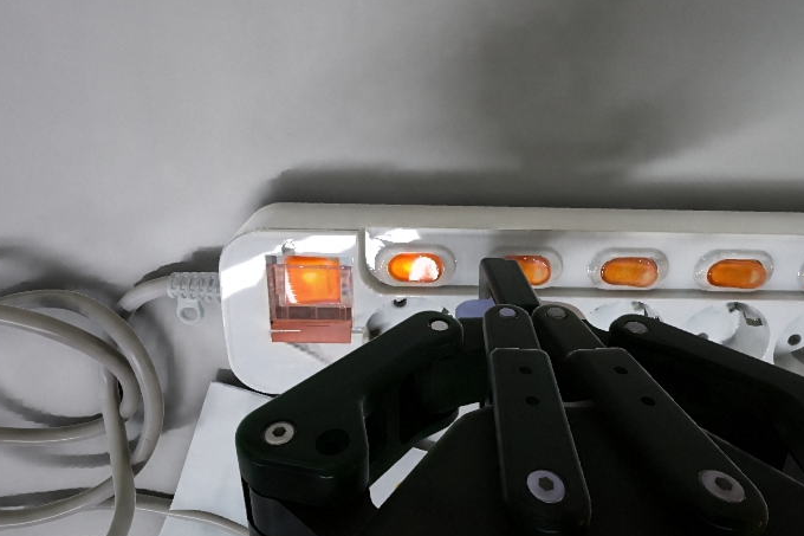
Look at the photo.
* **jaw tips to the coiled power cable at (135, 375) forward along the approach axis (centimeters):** 4.0
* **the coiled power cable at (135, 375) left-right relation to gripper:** left
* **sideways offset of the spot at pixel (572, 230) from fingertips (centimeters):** 3.2 to the right
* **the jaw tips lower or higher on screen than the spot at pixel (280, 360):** higher
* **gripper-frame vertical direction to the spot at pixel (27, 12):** up
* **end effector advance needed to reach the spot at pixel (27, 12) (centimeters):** 5.1
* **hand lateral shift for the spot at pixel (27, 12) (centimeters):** 17.8 to the left
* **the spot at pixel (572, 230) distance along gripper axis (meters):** 0.018
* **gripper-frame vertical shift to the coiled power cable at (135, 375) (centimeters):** 6.8 down
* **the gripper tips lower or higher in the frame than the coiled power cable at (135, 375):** higher
